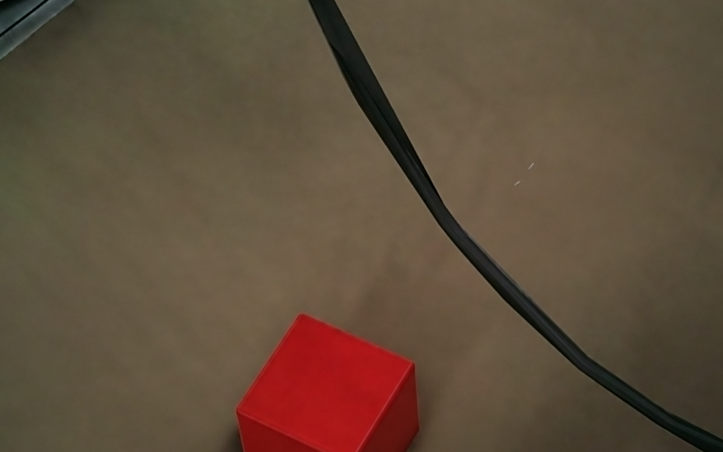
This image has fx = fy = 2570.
1. Find the depth of the spot at pixel (561, 3).
Approximately 110.9 cm
2. the red cube located at (366, 392) further from lens than the spot at pixel (260, 33)
(Y/N)
N
3. Guess how far the spot at pixel (219, 9) is from the lens.
Approximately 111.7 cm
4. What is the distance between the camera and the spot at pixel (357, 191)?
Approximately 105.8 cm
5. Could you estimate how far the spot at pixel (458, 392) is from the camera?
Approximately 100.1 cm
